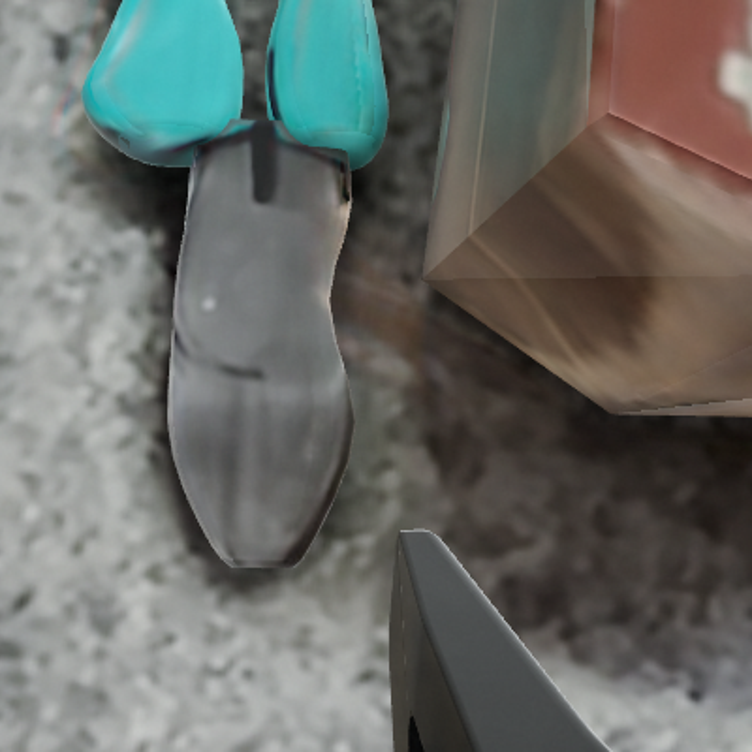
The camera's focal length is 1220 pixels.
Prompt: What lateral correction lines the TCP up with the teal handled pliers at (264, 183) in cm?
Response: Right: 0.7 centimetres.

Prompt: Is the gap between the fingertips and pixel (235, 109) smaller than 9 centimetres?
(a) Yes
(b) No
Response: (a) Yes

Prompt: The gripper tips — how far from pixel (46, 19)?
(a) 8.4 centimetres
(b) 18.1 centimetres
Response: (a) 8.4 centimetres

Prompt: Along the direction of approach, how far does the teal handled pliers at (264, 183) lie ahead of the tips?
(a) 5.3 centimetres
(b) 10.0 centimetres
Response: (a) 5.3 centimetres

